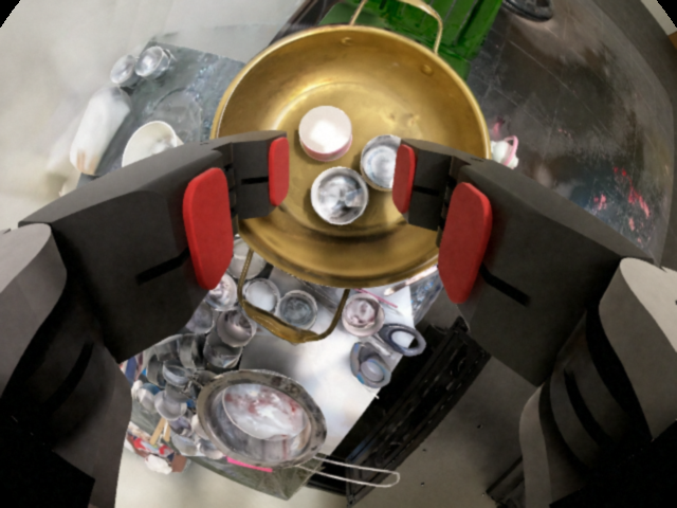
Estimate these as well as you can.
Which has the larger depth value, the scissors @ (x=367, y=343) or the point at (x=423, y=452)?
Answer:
The point at (x=423, y=452)
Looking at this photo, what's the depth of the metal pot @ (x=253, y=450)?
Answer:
26.5 cm
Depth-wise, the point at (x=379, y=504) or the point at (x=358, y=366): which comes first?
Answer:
The point at (x=358, y=366)
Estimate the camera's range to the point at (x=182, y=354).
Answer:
25.3 cm
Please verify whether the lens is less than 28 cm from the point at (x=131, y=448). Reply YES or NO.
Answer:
NO
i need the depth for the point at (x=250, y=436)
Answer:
28.4 cm
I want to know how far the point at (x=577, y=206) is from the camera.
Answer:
6.1 cm
